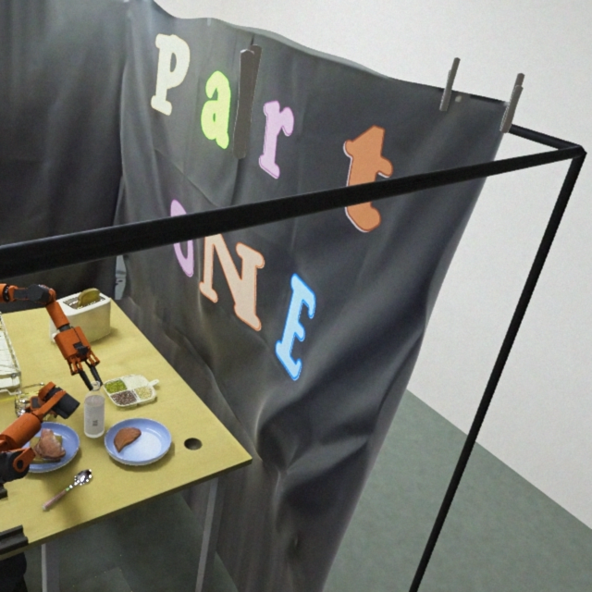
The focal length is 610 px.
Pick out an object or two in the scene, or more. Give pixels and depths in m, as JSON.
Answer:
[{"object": "bottle", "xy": [94, 410], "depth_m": 1.920}, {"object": "blue plate", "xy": [147, 446], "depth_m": 1.990}]

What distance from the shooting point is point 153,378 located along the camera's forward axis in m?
2.326

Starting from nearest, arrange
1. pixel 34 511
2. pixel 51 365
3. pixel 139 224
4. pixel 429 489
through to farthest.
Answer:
pixel 139 224
pixel 34 511
pixel 51 365
pixel 429 489

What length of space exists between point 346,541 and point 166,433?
1.156m

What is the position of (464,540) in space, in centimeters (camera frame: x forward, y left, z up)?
(285.5, -79.5, -115.2)

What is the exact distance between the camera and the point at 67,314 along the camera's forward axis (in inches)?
91.36

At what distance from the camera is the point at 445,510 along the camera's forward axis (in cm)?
165.3

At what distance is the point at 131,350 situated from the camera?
8.114 ft

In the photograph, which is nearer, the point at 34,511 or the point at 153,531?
the point at 34,511

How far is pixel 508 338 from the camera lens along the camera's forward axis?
4.634 feet

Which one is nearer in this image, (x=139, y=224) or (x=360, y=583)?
(x=139, y=224)

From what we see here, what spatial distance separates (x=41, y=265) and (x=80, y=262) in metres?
0.031

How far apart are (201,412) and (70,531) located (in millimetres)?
638

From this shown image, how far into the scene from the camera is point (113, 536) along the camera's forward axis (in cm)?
253.9

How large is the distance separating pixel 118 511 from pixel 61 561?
2.875ft

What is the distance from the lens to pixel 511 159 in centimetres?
95.5

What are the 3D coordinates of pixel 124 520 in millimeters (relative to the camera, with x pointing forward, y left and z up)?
(2624, 743, -971)

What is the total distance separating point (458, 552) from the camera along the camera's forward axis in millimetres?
2783
